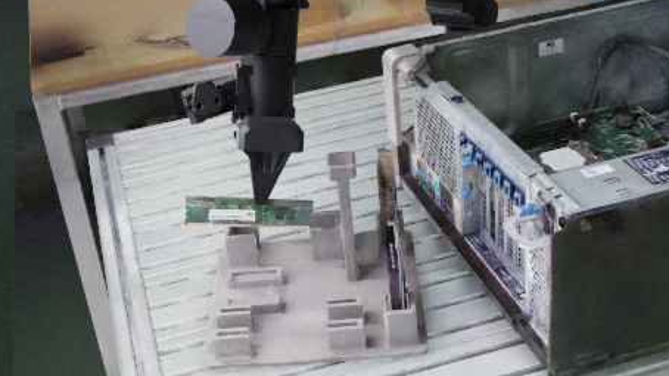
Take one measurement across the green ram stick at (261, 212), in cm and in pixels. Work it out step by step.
True span ≈ 12.9 cm
Edge pixels: (187, 210), (310, 214)
Span in pixels = √((310 - 187)² + (214 - 210)²) = 123 px
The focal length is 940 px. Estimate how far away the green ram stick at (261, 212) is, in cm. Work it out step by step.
Depth = focal length × true span / span in pixels = 940 × 12.9 / 123 = 98.6 cm
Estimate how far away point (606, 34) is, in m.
1.168
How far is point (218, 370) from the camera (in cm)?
90.7
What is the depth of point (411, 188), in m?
1.124
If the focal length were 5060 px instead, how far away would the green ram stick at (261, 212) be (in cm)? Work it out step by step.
Depth = focal length × true span / span in pixels = 5060 × 12.9 / 123 = 530.7 cm
